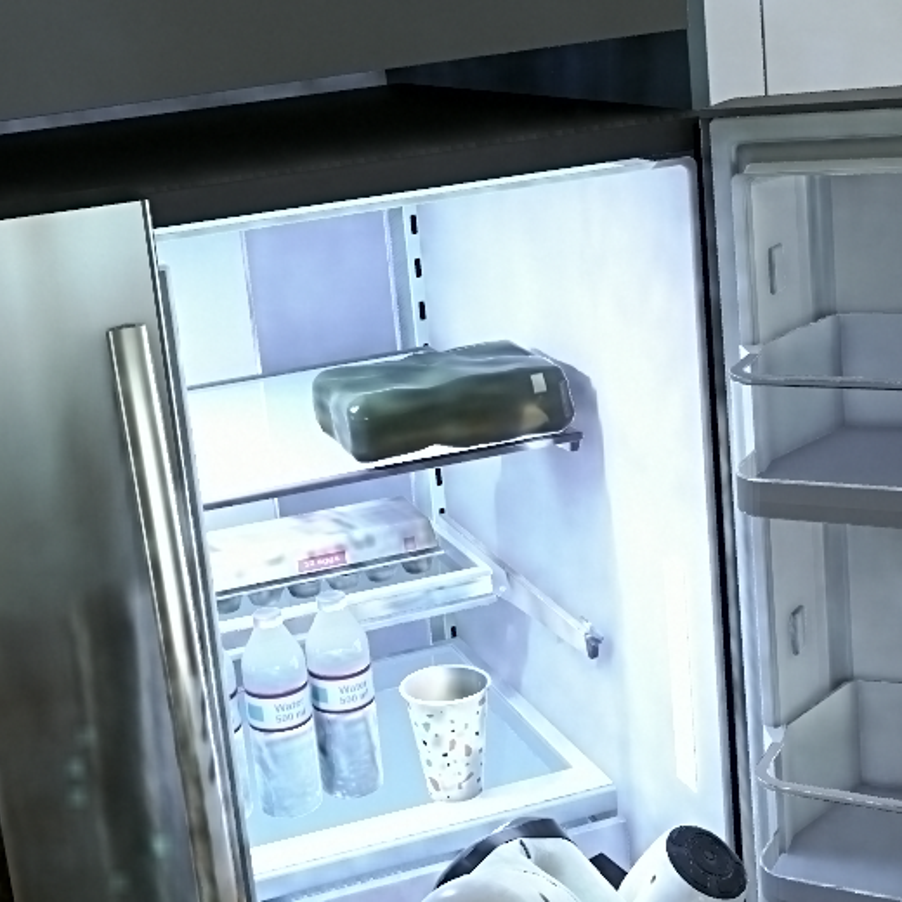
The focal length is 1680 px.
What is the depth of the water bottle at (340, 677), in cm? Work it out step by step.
True span: about 19.0 cm
Endpoints: (333, 610), (353, 797)
Span in pixels = sqrt((353 - 333)^2 + (797 - 610)^2) = 188 px
Depth = focal length * true span / span in pixels = 1680 * 19.0 / 188 = 169.8 cm
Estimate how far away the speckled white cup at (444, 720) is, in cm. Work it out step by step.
True span: about 13.1 cm
Endpoints: (444, 664), (444, 800)
Span in pixels = 800 - 664 = 136 px
Depth = focal length * true span / span in pixels = 1680 * 13.1 / 136 = 161.8 cm
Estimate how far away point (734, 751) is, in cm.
139.8
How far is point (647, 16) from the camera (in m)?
1.29
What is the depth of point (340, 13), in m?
1.21
